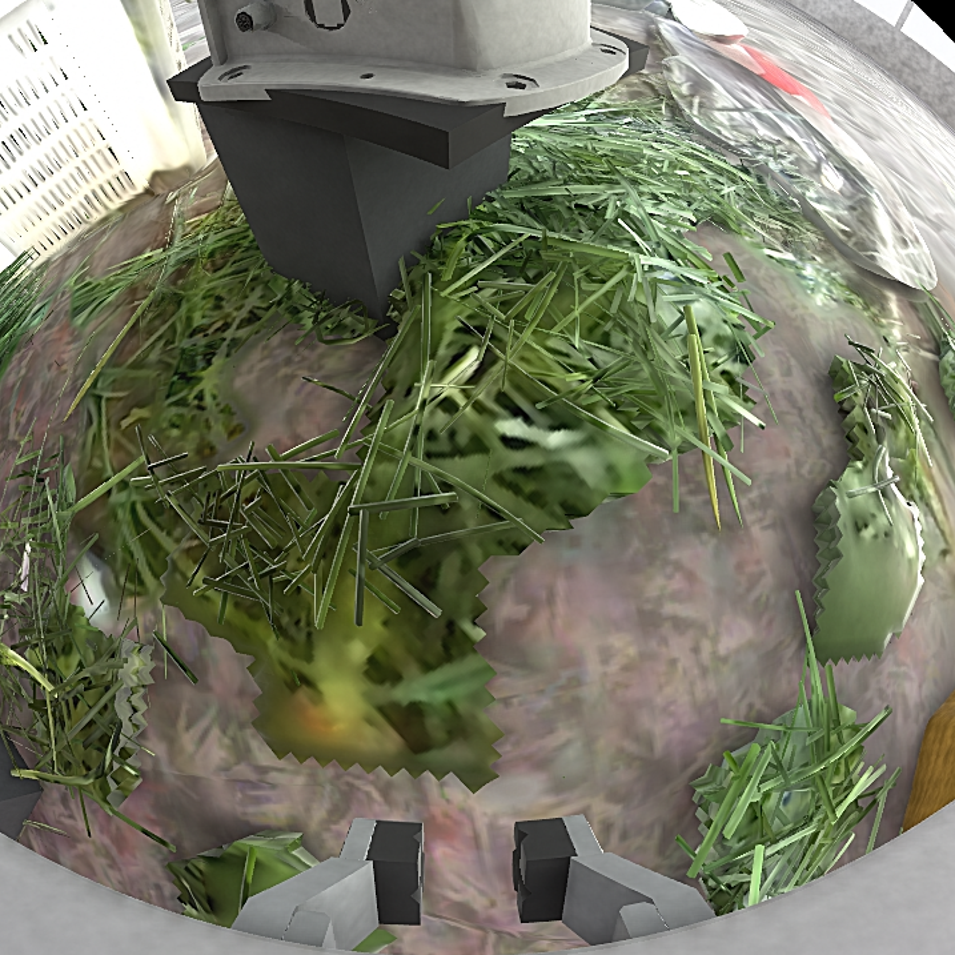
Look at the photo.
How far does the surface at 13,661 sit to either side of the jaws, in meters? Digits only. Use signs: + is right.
-0.324
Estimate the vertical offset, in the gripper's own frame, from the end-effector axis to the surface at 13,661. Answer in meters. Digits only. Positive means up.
-0.027
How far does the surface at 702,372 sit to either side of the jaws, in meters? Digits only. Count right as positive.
0.134
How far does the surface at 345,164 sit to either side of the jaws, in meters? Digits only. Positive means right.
-0.054
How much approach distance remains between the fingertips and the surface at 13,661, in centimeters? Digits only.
14.4
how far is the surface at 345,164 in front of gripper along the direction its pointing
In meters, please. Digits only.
0.074
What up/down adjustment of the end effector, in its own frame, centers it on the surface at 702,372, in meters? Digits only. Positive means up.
0.159
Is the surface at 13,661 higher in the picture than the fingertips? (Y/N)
Y.
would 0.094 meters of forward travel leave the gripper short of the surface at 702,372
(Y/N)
Y.
